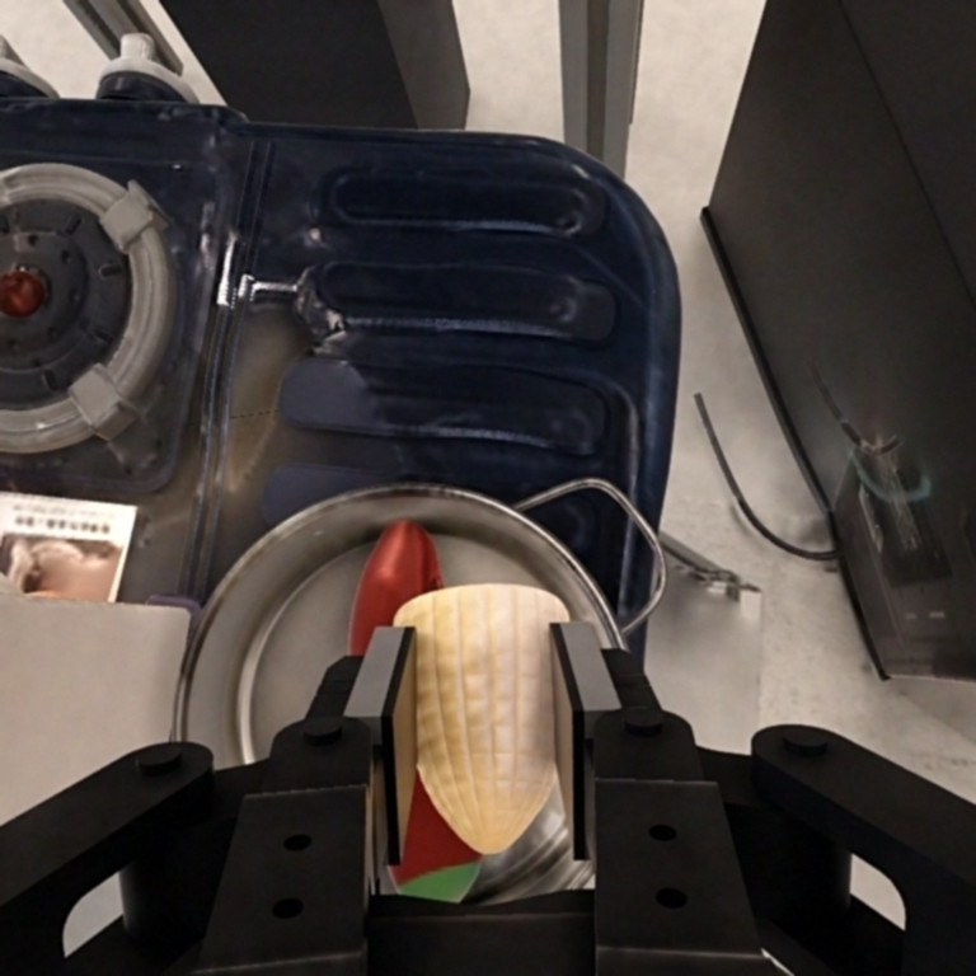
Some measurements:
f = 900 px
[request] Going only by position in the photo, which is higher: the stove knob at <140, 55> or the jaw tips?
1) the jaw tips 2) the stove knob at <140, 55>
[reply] 2
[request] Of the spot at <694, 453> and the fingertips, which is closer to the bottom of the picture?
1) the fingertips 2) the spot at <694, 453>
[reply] 1
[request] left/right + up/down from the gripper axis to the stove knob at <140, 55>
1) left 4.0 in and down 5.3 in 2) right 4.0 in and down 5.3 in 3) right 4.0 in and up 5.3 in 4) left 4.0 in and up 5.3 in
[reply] 4
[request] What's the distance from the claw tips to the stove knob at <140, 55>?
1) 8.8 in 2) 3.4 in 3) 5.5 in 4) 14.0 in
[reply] 1
